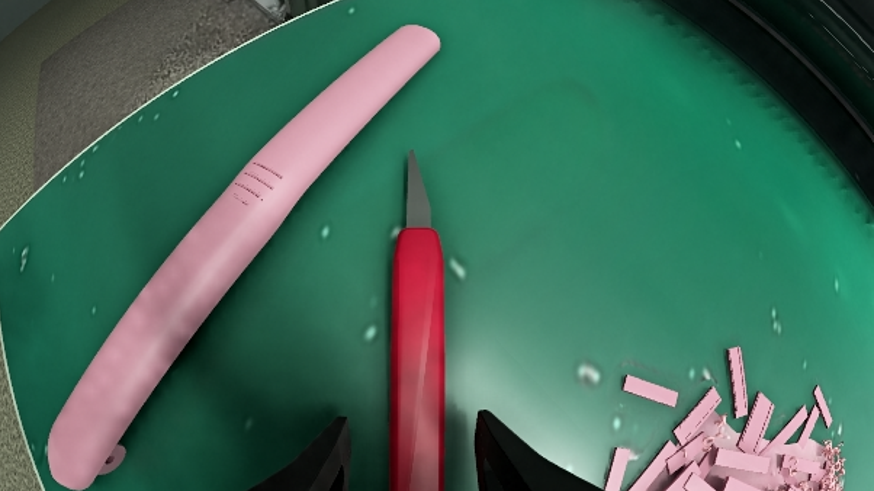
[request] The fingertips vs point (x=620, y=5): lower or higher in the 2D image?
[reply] lower
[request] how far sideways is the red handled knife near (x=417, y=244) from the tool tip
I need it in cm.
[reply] right 0.2
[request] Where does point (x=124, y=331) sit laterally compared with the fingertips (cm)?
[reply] left 9.8
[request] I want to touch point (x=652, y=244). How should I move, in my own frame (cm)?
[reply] right 10.3, up 4.0 and forward 5.1
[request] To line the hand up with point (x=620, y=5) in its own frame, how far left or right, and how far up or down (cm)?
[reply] right 16.6 and up 19.1
